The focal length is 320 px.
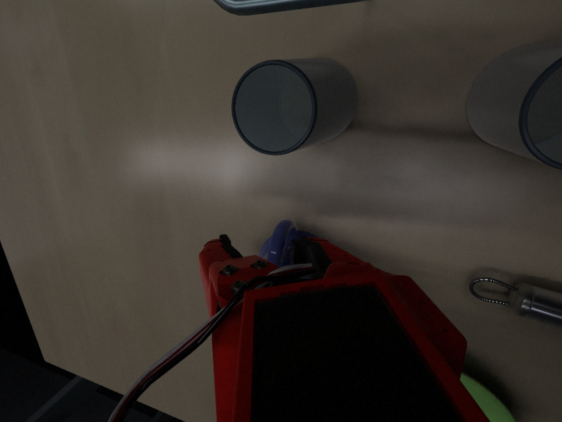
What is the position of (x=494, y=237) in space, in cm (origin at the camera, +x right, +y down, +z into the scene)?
(11.2, 1.4, 17.5)

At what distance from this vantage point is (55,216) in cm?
30.8

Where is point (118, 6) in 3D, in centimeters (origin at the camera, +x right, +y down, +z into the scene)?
(-10.8, -13.5, 20.5)

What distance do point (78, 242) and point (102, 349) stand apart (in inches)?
5.56

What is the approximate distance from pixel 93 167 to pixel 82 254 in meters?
0.10

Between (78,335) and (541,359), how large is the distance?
0.44 metres

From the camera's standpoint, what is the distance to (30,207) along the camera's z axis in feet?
1.04

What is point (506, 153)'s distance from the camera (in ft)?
0.53

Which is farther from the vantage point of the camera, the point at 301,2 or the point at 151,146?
the point at 151,146

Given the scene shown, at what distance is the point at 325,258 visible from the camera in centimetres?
14.0

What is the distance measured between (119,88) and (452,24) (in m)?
0.21

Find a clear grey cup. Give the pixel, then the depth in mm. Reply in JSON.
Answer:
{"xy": [277, 121], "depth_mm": 124}

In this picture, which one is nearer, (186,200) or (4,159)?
(186,200)

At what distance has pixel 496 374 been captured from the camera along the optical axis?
0.20 m

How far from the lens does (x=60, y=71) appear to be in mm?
241

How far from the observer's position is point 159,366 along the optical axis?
0.07 metres

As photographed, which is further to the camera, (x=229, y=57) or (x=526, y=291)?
(x=229, y=57)

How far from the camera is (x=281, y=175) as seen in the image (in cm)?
20.6
